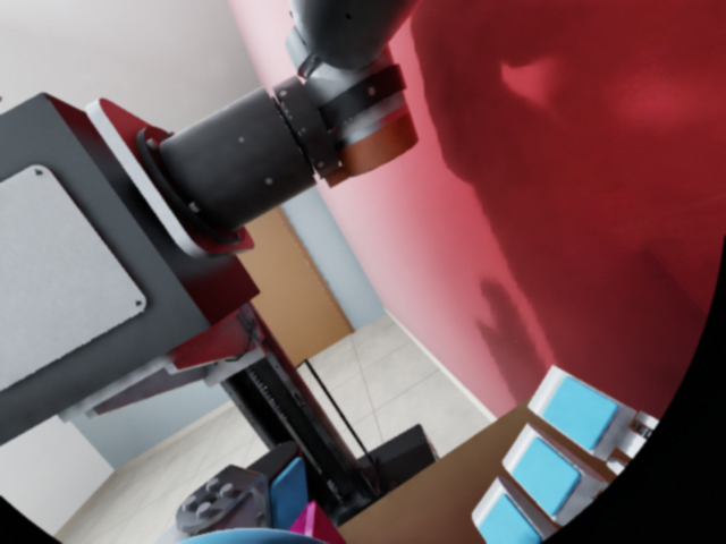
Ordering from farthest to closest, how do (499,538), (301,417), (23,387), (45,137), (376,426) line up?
1. (376,426)
2. (301,417)
3. (23,387)
4. (45,137)
5. (499,538)

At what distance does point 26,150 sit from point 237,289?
0.247 m

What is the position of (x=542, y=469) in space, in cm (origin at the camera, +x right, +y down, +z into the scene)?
(8.0, 8.8, 10.9)

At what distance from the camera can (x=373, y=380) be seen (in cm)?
182.6

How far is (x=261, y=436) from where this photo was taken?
0.580 meters

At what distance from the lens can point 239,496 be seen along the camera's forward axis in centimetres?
8.7

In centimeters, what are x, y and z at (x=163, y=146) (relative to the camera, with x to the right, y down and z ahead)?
(-23.2, -14.6, 28.5)

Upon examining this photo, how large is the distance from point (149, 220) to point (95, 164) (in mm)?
65

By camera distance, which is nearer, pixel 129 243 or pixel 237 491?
pixel 237 491

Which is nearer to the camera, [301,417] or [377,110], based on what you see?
[377,110]

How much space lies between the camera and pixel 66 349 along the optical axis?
0.883 feet

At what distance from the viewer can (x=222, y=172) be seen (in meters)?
0.285

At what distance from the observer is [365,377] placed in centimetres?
190.6

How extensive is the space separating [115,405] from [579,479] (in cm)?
50.3

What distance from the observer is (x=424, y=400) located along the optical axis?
139.8 centimetres

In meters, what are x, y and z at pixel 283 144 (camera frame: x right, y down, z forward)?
(-0.094, -0.150, 0.288)

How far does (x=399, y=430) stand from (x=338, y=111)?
57.55 inches

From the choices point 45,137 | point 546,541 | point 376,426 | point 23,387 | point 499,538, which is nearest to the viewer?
point 546,541

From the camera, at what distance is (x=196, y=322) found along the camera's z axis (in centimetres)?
28.2

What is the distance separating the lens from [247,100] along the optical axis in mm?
286

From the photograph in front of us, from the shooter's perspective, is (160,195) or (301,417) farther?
(301,417)

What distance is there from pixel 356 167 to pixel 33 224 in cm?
35.5

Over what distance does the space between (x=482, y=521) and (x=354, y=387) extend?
1.917m
